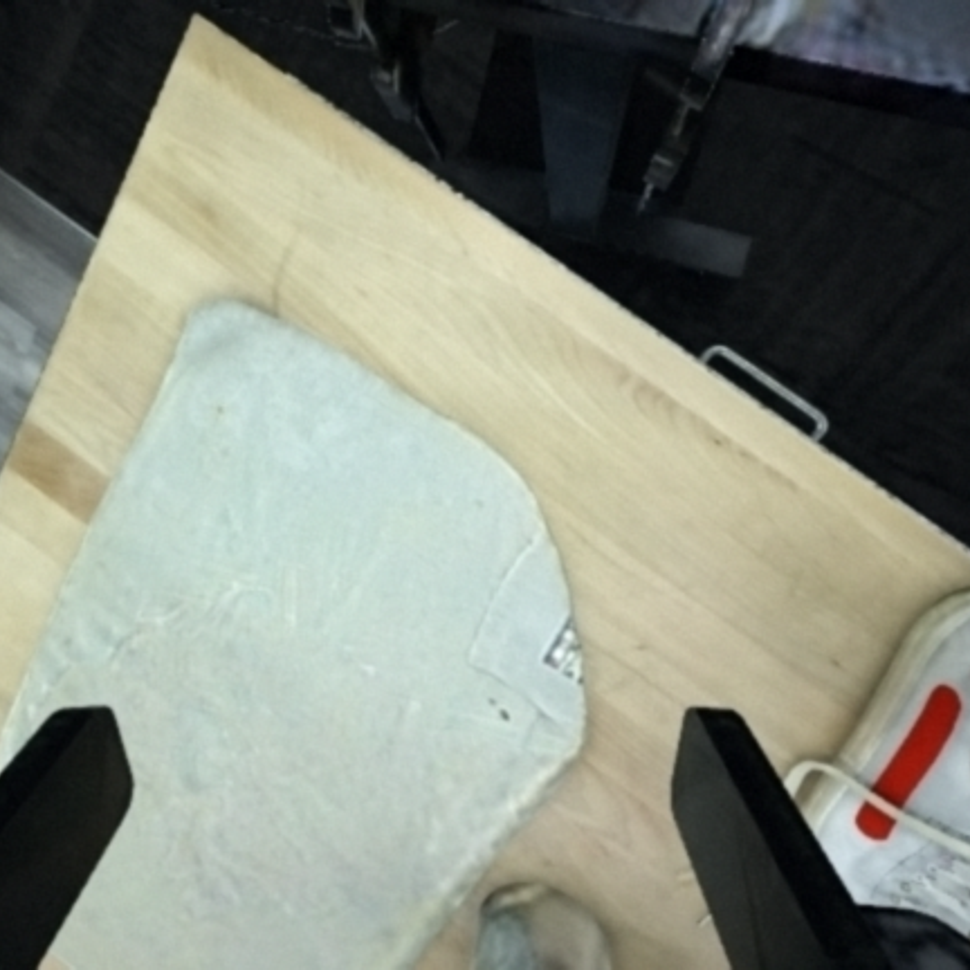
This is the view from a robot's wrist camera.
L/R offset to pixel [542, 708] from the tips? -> Right by 65 millimeters.
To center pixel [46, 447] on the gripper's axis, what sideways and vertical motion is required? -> Left by 278 millimeters, down by 57 millimeters.
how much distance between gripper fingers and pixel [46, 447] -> ~413 millimeters.
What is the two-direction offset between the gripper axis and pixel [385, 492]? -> Left by 34 millimeters, down by 67 millimeters.
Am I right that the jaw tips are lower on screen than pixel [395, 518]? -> Yes.
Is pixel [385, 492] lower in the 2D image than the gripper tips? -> No.
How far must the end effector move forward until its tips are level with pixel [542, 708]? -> ~198 millimeters.
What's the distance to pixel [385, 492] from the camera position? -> ~349 millimeters.
